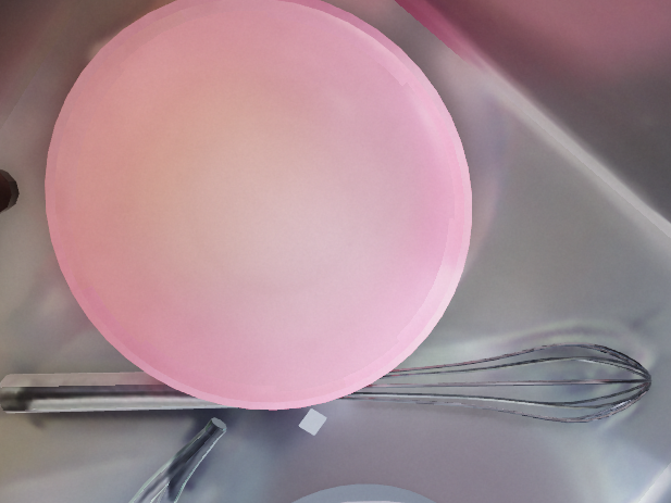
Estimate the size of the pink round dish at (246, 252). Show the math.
Physical size ≈ 19.8 cm
Edges: (105, 45), (412, 352)
Apparent size = √((412 − 105)² + (352 − 45)²) = 434 px
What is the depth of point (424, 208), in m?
0.333
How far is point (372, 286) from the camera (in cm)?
34.6
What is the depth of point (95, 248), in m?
0.304
